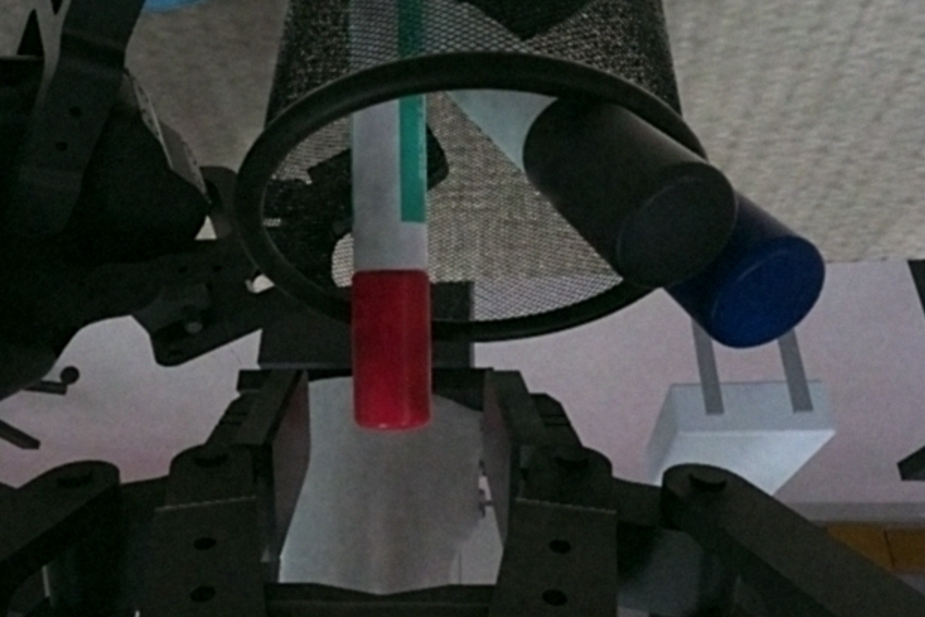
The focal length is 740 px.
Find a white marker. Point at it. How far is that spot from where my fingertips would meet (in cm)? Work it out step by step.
Where the fingertips would meet: at (396, 424), depth ≈ 15.3 cm
White marker: at (403, 216), depth ≈ 16.0 cm
Ahead = object depth − fingertip depth = 16.0 − 15.3 = 0.7 cm
Right of the fingertips ≈ 0.2 cm
Down from the fingertips ≈ -4.3 cm
Straight-line distance = √(ahead² + right² + down²) = √(0.7² + 0.2² + (-4.3)²) = 4.4 cm
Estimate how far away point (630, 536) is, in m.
0.105
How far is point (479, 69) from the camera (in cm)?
10.5
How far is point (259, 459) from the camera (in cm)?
12.1
